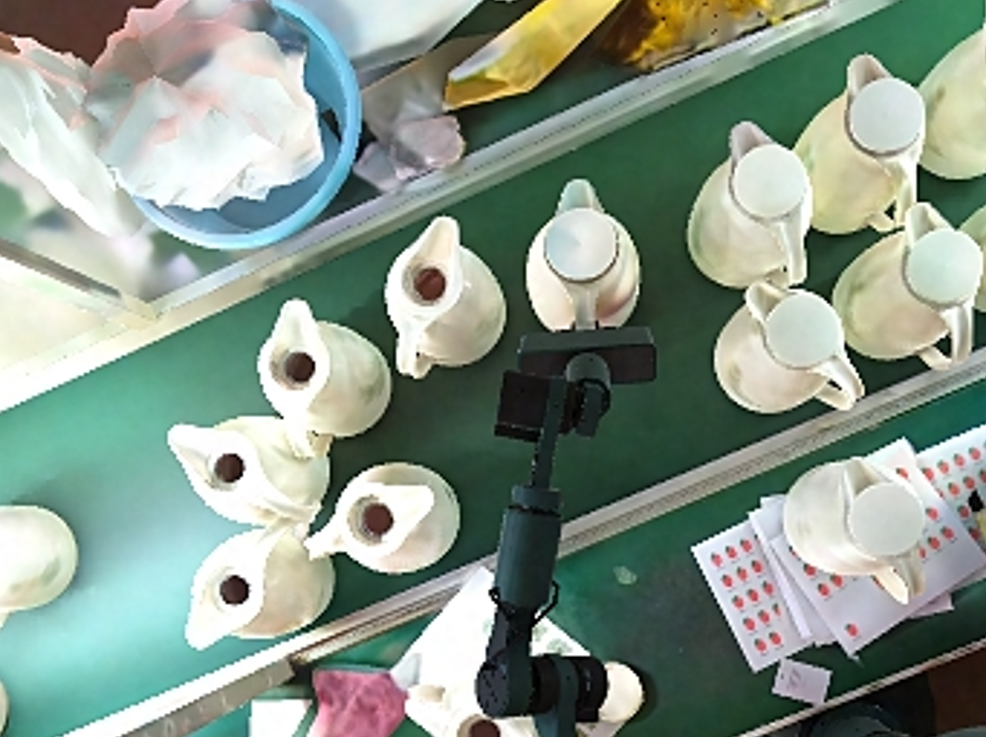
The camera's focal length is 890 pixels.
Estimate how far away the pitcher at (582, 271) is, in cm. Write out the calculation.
Real size: about 17.4 cm
Edges: (582, 179), (582, 328)
Size in pixels = 328 - 179 = 149 px
Distance = focal length * real size / size in pixels = 890 * 17.4 / 149 = 103.9 cm
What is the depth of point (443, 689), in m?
1.20
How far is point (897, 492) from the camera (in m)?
1.01
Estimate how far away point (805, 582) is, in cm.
121.5
